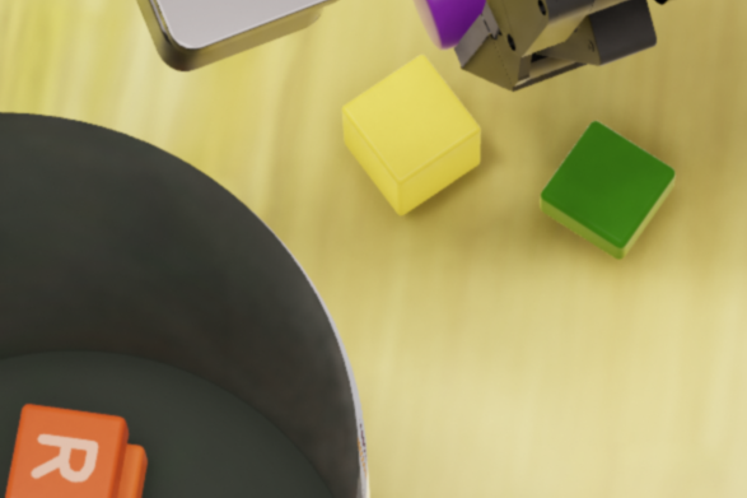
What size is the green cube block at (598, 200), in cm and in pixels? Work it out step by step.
Actual size ≈ 3.3 cm
Endpoints: (577, 234), (636, 145)
Size in the image = √((636 - 577)² + (234 - 145)²) = 107 px
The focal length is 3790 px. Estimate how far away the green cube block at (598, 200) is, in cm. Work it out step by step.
Depth = focal length × actual size / size in the image = 3790 × 3.3 / 107 = 116.9 cm
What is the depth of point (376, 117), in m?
1.151
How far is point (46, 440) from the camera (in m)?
1.112
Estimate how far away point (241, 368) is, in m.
1.112
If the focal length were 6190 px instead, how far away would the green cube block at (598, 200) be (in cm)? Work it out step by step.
Depth = focal length × actual size / size in the image = 6190 × 3.3 / 107 = 190.9 cm
